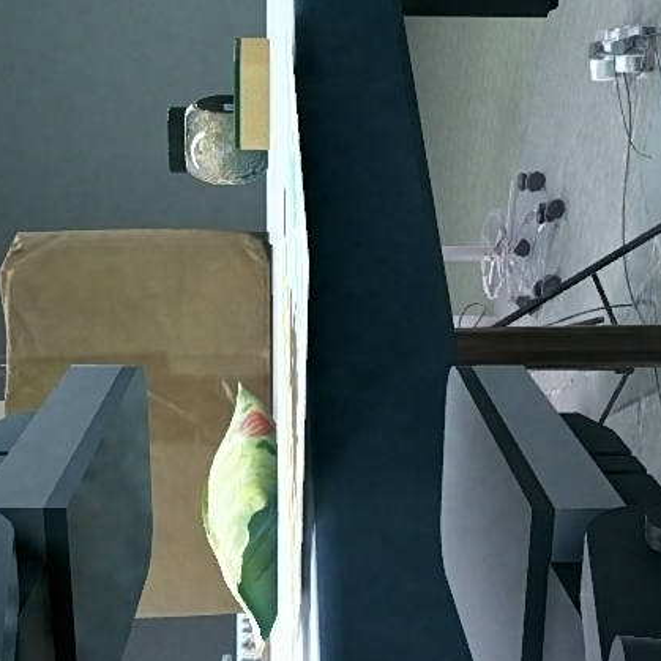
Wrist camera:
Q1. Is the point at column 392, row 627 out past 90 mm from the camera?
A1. yes

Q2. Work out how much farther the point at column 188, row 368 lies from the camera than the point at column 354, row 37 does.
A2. about 401 mm

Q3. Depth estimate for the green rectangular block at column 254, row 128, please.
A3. about 916 mm

